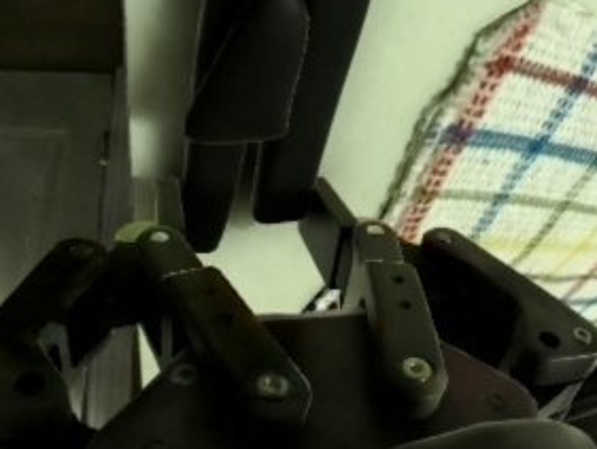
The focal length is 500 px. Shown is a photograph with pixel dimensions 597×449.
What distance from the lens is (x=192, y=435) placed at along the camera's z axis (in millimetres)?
72

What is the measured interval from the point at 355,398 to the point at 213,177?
3.24 inches

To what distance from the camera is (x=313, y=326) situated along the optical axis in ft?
0.330

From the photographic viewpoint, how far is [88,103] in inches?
39.21

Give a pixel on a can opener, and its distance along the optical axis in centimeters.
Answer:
(275, 84), 11.1 centimeters

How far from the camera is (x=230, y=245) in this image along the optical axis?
19.5cm

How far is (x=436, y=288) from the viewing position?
0.137 metres

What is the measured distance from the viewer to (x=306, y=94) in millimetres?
127

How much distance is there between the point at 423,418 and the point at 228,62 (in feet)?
0.264

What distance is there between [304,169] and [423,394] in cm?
8.6

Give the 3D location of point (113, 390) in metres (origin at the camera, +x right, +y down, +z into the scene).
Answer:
(-0.240, 0.231, 0.628)

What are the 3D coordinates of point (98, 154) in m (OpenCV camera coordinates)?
(-0.384, -0.135, 0.912)

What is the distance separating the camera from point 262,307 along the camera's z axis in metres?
0.238

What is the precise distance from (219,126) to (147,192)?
0.191ft

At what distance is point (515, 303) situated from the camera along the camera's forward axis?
0.114 metres

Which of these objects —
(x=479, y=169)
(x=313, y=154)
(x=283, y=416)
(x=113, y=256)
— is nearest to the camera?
(x=283, y=416)

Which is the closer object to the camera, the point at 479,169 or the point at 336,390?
the point at 336,390
